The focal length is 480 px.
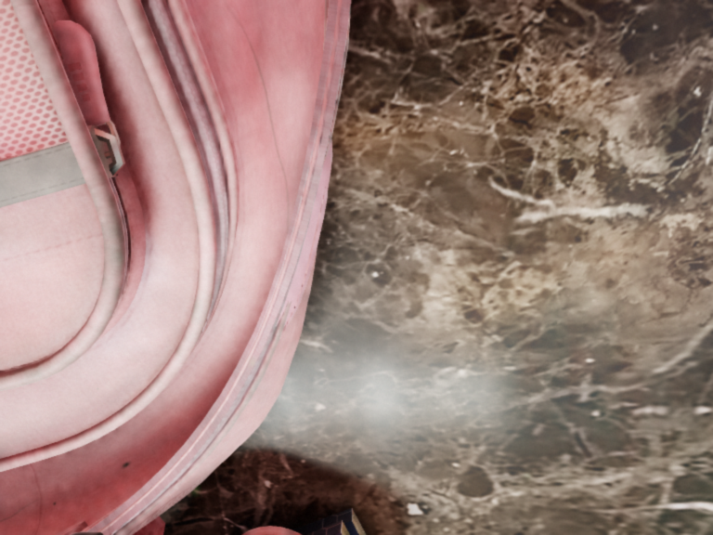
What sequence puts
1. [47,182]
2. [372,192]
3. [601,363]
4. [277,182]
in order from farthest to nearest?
[601,363], [372,192], [277,182], [47,182]

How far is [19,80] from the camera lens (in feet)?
0.377

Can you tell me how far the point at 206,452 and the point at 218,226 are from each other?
0.235 feet

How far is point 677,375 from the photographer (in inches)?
7.93

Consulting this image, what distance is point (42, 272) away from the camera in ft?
0.423

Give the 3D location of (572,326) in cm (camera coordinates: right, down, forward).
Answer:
(8.6, 2.4, 19.4)

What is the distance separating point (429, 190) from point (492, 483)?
135 millimetres

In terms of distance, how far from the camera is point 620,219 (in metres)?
0.181

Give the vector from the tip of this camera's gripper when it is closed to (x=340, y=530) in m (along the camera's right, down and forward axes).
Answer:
(-0.003, 0.054, 0.109)

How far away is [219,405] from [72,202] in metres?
0.069

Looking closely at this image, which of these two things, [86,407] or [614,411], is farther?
[614,411]

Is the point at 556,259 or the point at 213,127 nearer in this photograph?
the point at 213,127

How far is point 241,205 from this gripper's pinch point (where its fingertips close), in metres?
0.095

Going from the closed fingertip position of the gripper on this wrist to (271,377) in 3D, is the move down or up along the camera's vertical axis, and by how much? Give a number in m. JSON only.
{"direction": "up", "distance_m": 0.020}

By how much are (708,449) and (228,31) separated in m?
0.252

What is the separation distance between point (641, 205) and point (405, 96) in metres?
0.097

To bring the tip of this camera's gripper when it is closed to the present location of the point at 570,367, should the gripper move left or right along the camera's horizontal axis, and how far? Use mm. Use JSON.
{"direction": "right", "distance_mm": 92}

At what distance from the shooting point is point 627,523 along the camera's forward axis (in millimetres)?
224

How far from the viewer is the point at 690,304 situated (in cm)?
19.2

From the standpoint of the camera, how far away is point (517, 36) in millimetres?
161

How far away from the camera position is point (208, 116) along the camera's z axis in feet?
0.427

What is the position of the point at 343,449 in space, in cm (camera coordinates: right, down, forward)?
(-0.5, 7.8, 20.8)

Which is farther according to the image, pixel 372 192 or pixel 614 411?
pixel 614 411

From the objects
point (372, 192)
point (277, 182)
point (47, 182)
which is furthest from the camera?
point (372, 192)

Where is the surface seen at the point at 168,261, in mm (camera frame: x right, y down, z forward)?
(-55, -2, 141)

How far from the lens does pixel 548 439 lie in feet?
0.687

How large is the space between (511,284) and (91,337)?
144 mm
